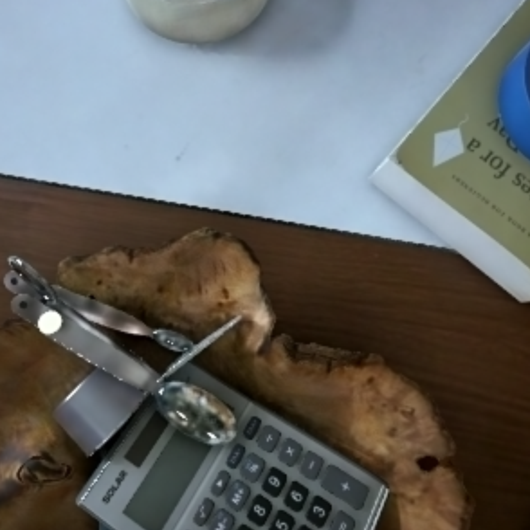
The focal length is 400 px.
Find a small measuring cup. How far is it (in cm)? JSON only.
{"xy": [100, 395], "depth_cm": 21.7}
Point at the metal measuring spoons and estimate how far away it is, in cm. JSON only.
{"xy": [195, 422], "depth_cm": 22.4}
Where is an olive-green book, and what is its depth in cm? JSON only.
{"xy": [455, 172], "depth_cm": 25.7}
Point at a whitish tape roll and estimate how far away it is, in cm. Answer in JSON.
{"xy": [190, 20], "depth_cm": 28.4}
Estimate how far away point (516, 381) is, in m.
0.278
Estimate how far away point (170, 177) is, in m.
0.296
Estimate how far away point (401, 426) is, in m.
0.228
